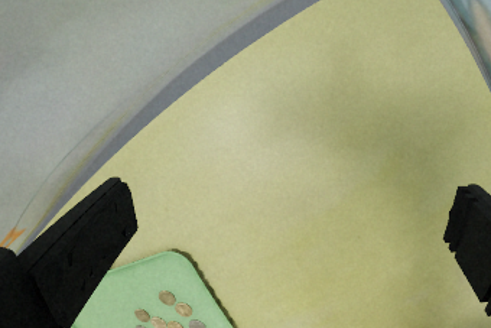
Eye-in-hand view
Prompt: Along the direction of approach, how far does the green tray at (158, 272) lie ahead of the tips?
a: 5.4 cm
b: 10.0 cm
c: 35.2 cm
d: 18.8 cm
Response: d

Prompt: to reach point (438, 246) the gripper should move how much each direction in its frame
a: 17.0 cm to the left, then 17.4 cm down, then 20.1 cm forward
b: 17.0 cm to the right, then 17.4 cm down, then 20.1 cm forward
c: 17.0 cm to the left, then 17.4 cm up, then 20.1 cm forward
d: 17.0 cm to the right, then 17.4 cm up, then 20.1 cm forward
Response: b

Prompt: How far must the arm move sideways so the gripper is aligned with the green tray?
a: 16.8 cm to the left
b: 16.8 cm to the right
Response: a

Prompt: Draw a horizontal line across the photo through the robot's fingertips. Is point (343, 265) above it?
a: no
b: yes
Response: a

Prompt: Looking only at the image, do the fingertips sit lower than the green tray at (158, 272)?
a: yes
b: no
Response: b

